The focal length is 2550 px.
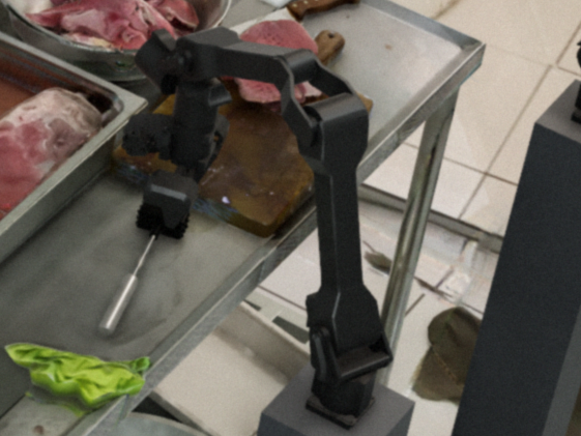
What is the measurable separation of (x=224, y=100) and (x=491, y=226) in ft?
5.617

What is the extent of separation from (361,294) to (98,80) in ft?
1.845

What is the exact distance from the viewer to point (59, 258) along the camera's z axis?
10.674 ft

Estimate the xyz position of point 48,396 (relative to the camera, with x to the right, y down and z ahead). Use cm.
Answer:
(-29.0, 21.3, 305.4)

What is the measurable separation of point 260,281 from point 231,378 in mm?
732

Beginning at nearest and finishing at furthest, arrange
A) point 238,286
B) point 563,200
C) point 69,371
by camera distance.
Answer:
point 69,371 < point 238,286 < point 563,200

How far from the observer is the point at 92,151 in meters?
3.271

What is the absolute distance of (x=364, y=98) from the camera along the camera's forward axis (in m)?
3.583

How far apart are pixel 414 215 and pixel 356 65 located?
33.1 centimetres

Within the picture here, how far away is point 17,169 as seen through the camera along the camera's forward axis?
10.763ft

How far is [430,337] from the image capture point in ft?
15.048

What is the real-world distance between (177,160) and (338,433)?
410mm

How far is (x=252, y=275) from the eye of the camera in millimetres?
3280

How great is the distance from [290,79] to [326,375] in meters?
0.361

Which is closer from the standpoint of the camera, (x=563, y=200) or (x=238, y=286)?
(x=238, y=286)

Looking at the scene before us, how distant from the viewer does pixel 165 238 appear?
331.7 cm

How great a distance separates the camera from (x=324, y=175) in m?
2.973

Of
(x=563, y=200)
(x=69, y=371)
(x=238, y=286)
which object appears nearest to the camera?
(x=69, y=371)

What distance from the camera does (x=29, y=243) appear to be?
10.716 ft

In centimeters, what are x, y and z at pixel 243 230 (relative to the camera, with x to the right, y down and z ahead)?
(-6.1, 1.6, 335.5)

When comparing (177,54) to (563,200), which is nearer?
(177,54)

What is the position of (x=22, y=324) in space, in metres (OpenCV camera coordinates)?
(-0.331, 0.132, 3.145)
